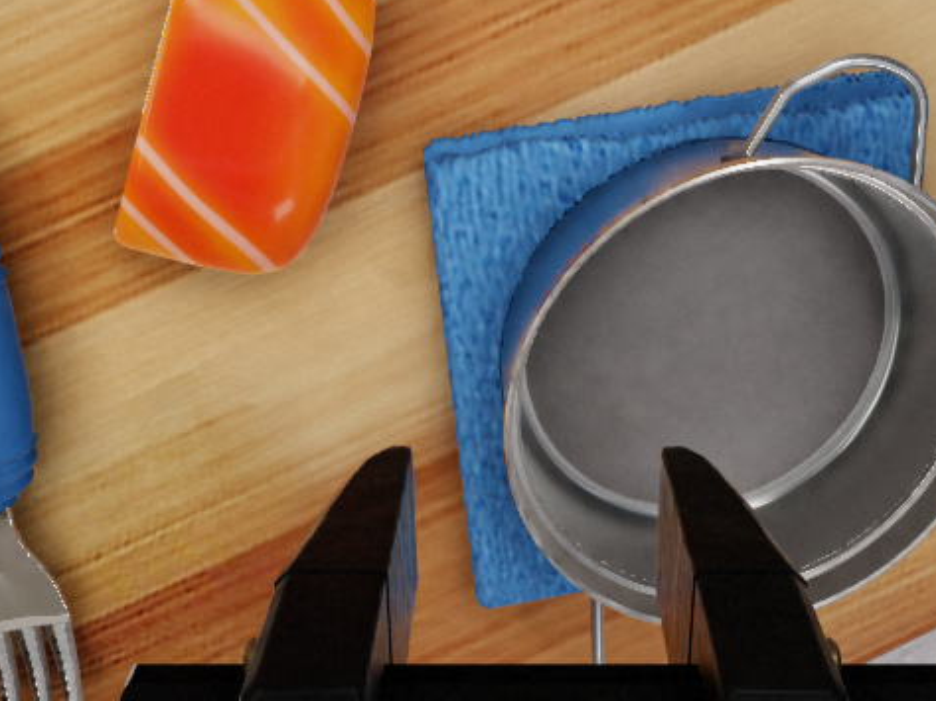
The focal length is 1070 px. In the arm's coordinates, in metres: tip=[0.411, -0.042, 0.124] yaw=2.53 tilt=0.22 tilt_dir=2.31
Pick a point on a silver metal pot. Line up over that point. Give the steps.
Silver metal pot: at (727, 318)
Where the gripper would land: (472, 351)
Gap right in the picture ≈ 0.055 m
Gap up in the picture ≈ 0.001 m
Picture right, in the arm's axes = (cos(yaw), sin(yaw)) = (cos(2.53), sin(2.53)) = (-0.819, 0.574)
Picture up, in the arm's axes = (-sin(yaw), cos(yaw)) = (-0.574, -0.819)
Move = gap right × picture right + gap up × picture up = 0.055 × (-0.819, 0.574) + 0.001 × (-0.574, -0.819) = (-0.046, 0.031) m
Goal = tip + move = (0.411, -0.042) + (-0.046, 0.031) = (0.365, -0.011) m
Length of the move = √((-0.046)² + 0.031²) = 0.055 m
Lined up before the move (within 0.02 m)? 0.055 ≥ 0.02, so no
